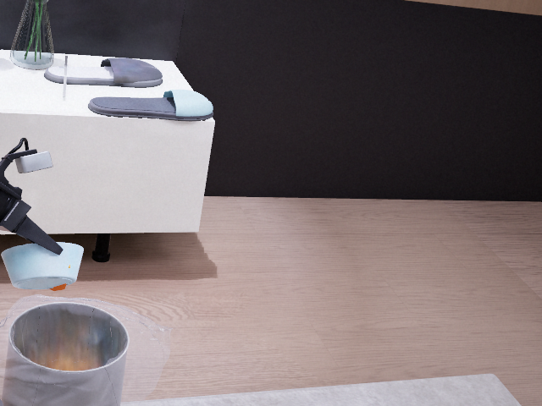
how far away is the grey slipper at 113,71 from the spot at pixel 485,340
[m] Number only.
1.10

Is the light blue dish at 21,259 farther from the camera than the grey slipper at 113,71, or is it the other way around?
grey slipper

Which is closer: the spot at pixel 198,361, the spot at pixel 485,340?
spot at pixel 198,361

